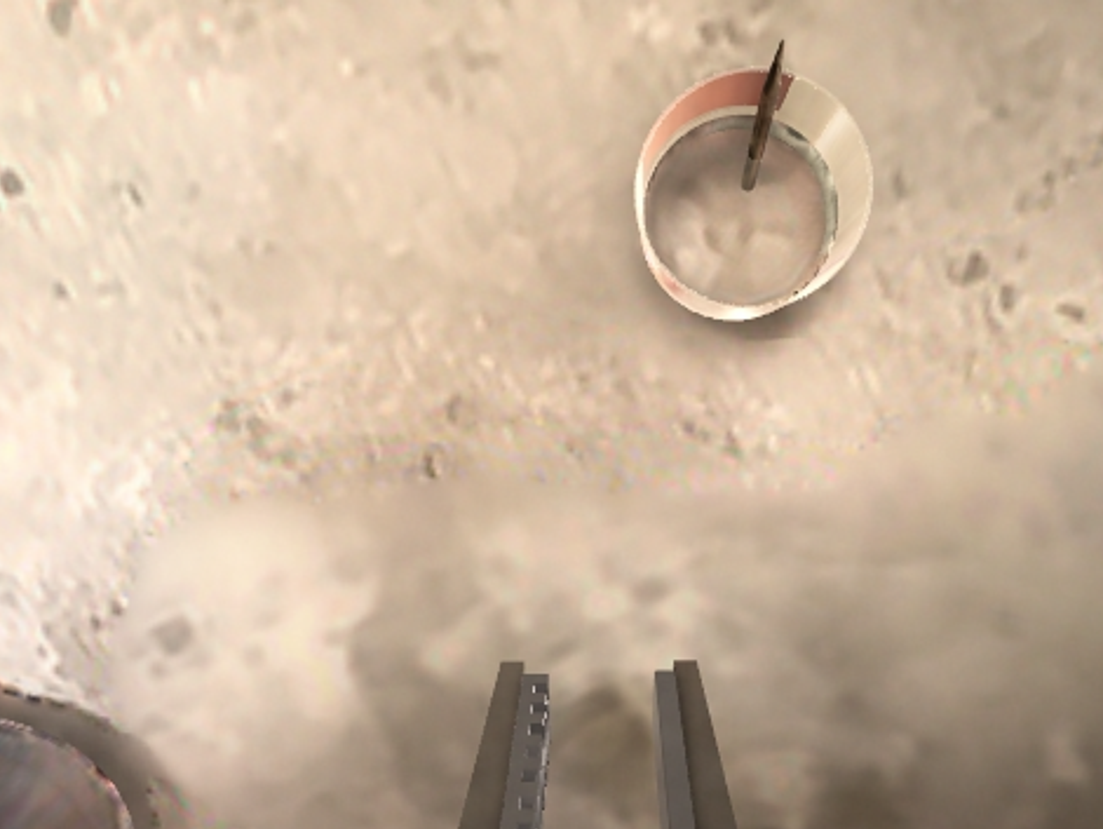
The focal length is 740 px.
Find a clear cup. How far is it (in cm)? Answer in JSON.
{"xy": [695, 217], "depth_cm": 20.9}
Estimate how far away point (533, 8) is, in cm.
23.6
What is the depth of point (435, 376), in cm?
25.0
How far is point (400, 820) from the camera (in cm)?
26.9
